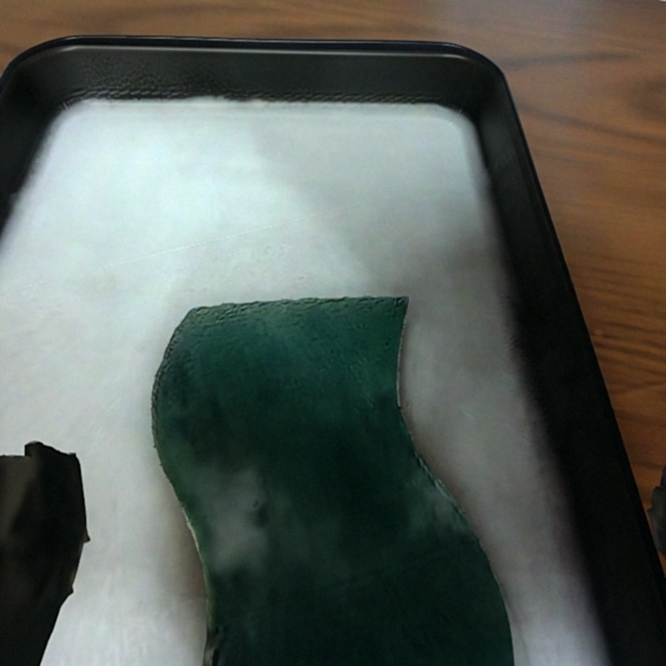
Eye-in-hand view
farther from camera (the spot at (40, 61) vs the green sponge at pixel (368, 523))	the spot at (40, 61)
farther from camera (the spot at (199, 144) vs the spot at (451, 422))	the spot at (199, 144)
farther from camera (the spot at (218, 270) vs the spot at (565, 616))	the spot at (218, 270)
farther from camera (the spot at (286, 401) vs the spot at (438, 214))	the spot at (438, 214)
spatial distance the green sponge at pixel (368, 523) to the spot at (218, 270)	10cm
